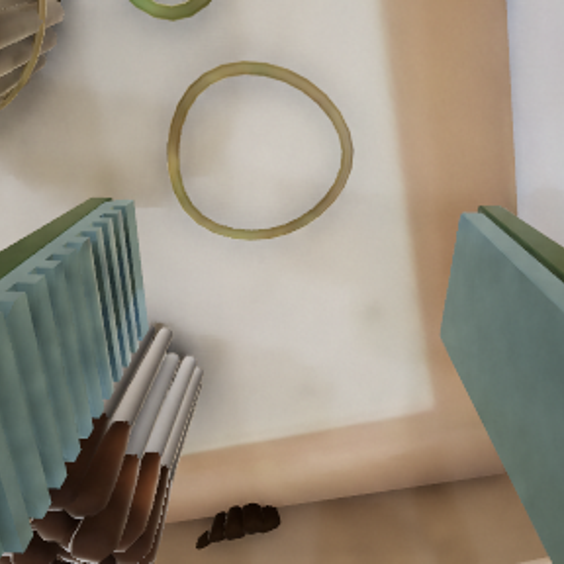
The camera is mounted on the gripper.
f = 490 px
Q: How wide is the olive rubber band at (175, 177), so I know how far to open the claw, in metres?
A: ~0.043 metres
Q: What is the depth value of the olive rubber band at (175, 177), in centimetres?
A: ~11.6 centimetres
